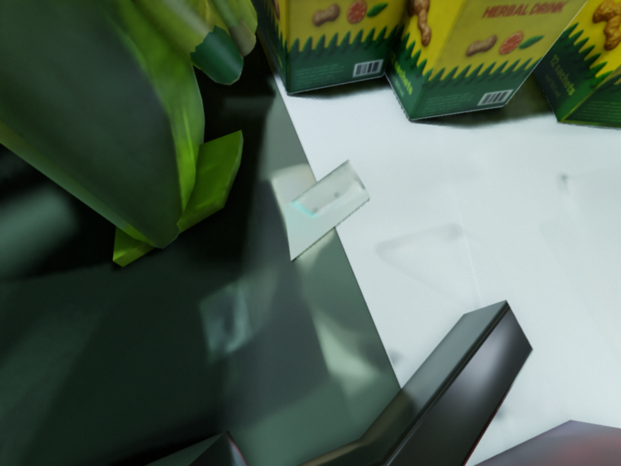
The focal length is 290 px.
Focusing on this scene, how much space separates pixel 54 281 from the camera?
11.8cm

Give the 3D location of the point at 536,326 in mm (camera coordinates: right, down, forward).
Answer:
(95, 39, 122)

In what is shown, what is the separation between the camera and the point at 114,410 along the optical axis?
101 mm

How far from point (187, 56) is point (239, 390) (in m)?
0.132

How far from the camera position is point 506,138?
169 mm

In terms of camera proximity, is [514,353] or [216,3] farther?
[216,3]

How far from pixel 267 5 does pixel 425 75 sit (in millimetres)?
94

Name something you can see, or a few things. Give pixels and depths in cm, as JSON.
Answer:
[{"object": "bright green slab", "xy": [227, 159], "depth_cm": 13.8}]

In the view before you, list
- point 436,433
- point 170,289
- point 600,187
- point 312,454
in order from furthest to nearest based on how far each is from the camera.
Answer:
point 600,187 → point 170,289 → point 312,454 → point 436,433

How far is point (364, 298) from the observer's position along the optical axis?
0.123 m

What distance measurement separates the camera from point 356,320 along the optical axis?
0.390ft

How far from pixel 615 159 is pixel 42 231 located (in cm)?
29.8

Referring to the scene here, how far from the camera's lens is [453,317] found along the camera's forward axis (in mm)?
122

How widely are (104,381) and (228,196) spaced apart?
87 mm

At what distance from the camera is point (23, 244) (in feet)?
0.408

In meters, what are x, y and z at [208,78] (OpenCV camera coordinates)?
(-0.061, -0.093, 0.176)

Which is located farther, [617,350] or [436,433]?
[617,350]

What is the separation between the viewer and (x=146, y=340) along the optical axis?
0.111 meters
